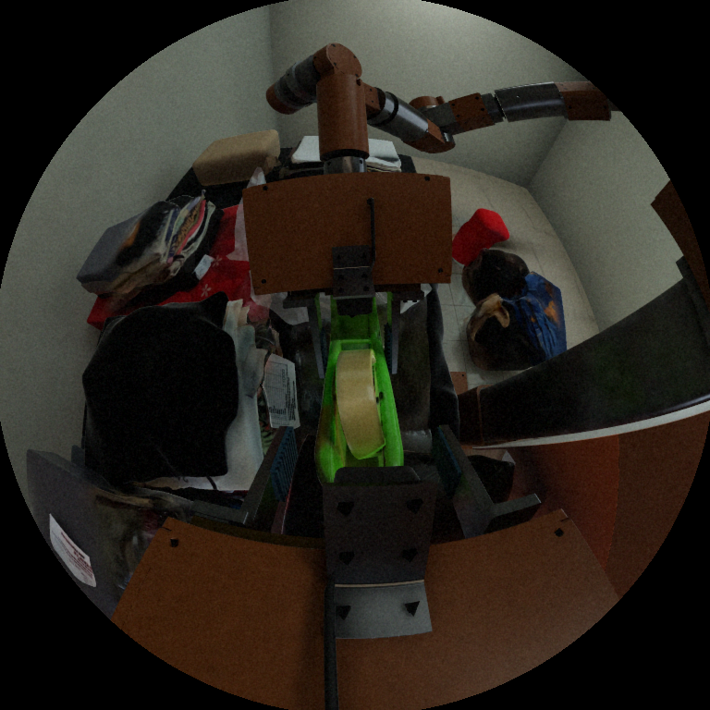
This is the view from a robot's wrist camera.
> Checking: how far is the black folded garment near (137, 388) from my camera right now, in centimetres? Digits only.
18.9
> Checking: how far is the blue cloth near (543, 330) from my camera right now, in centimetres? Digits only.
105.1
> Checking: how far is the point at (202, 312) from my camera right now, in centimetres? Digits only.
25.4
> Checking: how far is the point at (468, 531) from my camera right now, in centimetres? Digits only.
8.7
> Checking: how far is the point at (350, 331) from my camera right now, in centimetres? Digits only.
25.2
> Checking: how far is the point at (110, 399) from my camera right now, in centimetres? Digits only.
18.4
